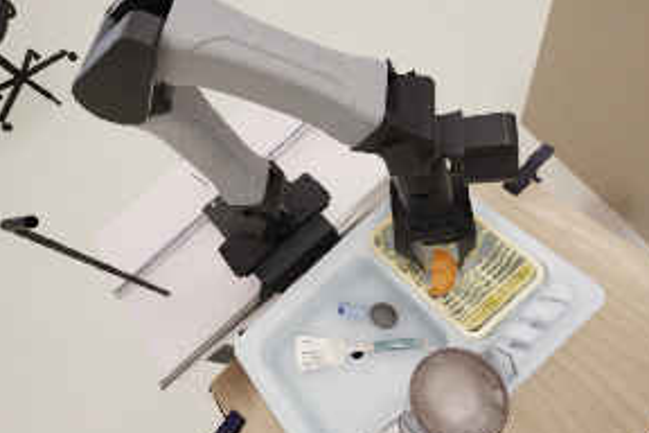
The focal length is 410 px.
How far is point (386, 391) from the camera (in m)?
0.545
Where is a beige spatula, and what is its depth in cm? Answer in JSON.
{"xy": [334, 346], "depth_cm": 58.9}
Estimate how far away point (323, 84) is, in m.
0.322
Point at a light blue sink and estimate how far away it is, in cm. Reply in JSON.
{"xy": [316, 404], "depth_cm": 56.5}
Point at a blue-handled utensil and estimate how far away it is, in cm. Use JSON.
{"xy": [388, 312], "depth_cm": 58.4}
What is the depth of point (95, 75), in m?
0.313
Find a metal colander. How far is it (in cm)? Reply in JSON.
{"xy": [454, 380], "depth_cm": 46.8}
